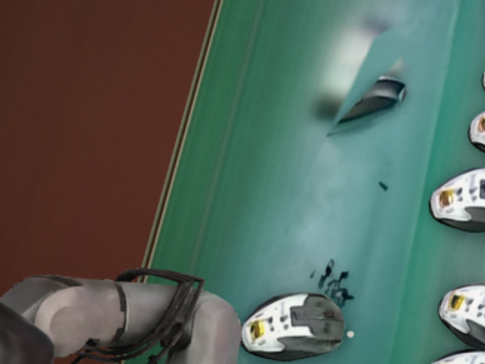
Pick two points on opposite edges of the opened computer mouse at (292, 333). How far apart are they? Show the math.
Actual size ≈ 7.6 cm
Endpoints: (292, 292), (292, 359)
Apparent size = 359 - 292 = 67 px
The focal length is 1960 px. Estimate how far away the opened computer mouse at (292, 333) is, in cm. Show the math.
Depth = focal length * actual size / apparent size = 1960 * 7.6 / 67 = 222.3 cm
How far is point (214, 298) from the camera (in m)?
2.042
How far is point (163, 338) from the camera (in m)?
2.048
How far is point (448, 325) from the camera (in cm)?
222.4
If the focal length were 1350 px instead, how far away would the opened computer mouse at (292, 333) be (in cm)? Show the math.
Depth = focal length * actual size / apparent size = 1350 * 7.6 / 67 = 153.1 cm
